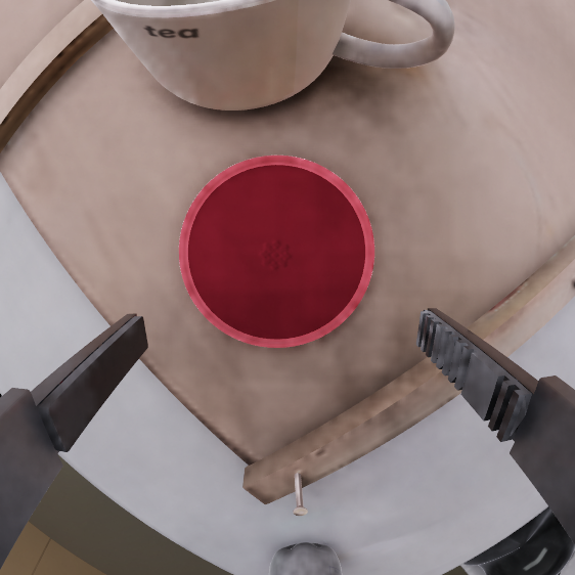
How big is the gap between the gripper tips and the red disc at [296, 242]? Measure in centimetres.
5.6 centimetres
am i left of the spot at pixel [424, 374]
yes
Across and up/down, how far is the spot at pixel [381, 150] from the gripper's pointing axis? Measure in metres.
right: 0.047 metres / up: 0.068 metres
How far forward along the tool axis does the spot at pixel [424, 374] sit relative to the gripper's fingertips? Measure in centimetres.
4.2 centimetres
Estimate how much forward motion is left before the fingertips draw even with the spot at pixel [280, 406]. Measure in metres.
0.054 metres
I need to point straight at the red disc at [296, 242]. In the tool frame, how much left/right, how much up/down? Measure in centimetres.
right: 0.7 centimetres / up: 2.2 centimetres
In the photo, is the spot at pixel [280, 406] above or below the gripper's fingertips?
below
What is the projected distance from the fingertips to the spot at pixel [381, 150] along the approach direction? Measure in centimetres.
5.4 centimetres
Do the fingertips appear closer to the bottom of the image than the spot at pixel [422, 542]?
no
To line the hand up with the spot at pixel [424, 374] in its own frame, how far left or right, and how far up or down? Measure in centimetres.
right: 7.6 centimetres / down: 4.3 centimetres
